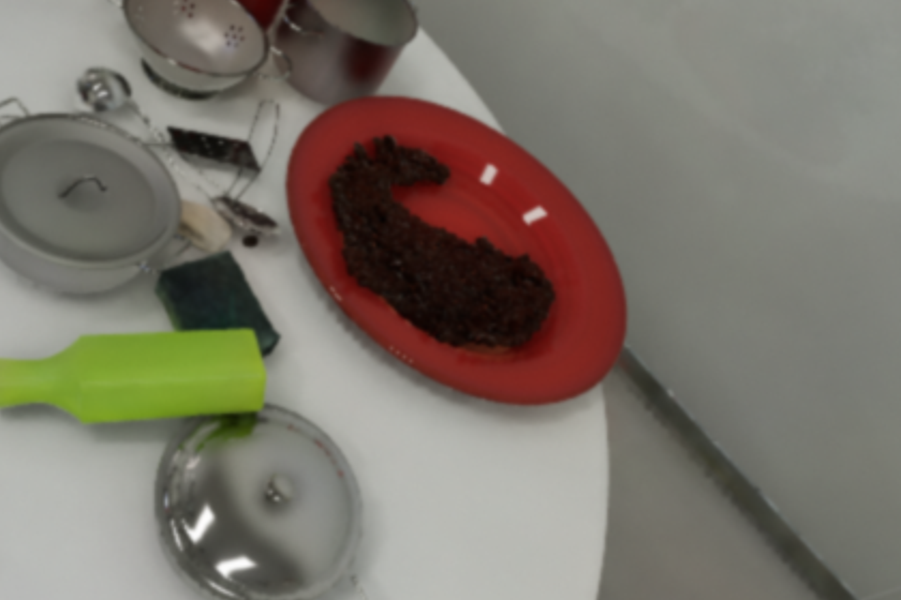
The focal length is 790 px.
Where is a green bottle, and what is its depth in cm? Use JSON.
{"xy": [63, 382], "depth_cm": 34.6}
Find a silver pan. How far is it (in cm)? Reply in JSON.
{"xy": [181, 571], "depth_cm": 33.6}
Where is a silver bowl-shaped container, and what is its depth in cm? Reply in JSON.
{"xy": [161, 31], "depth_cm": 53.9}
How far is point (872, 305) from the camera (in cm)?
66.6
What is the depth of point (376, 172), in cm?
54.6
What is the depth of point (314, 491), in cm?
36.1
